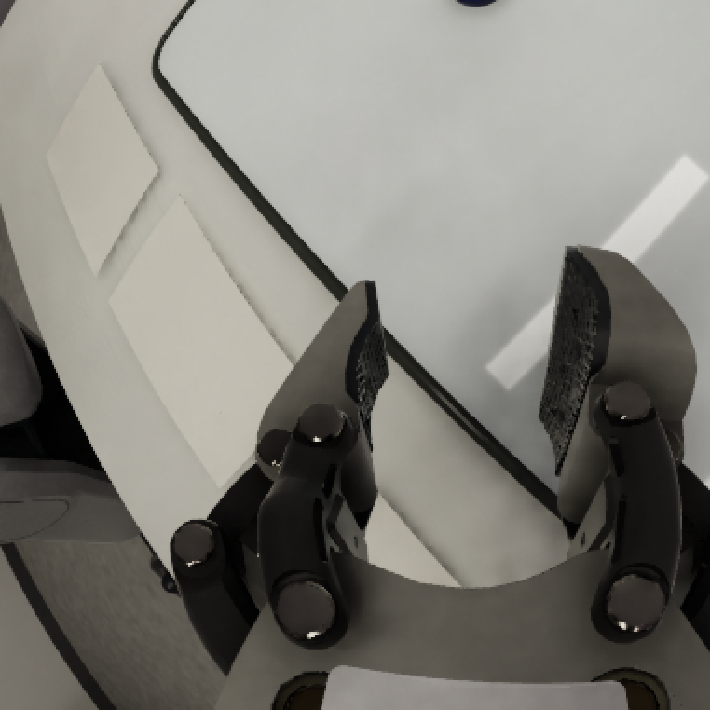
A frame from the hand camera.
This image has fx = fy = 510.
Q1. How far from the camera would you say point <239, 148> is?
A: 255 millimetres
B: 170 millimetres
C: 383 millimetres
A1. A: 255 millimetres

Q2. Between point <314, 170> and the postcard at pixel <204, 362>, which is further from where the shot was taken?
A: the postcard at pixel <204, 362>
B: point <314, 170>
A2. A: the postcard at pixel <204, 362>

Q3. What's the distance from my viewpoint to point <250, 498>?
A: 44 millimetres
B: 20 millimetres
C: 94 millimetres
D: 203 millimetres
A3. C: 94 millimetres

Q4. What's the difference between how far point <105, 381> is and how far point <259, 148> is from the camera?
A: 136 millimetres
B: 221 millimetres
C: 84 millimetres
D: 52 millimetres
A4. C: 84 millimetres

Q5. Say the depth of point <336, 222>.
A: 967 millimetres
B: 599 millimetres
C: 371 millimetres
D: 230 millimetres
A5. D: 230 millimetres

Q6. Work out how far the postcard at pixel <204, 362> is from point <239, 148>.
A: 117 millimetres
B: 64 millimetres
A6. A: 117 millimetres

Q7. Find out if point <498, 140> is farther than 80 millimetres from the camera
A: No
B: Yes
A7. B: Yes

